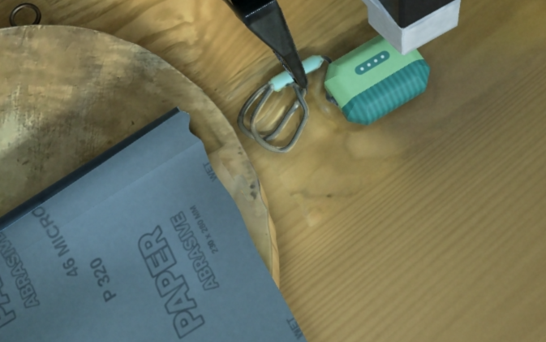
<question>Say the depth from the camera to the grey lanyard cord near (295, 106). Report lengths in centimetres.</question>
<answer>roughly 44.1 cm</answer>
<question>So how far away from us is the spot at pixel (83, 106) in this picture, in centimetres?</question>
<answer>roughly 41.0 cm</answer>
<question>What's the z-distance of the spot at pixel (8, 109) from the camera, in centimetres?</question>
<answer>roughly 41.5 cm</answer>
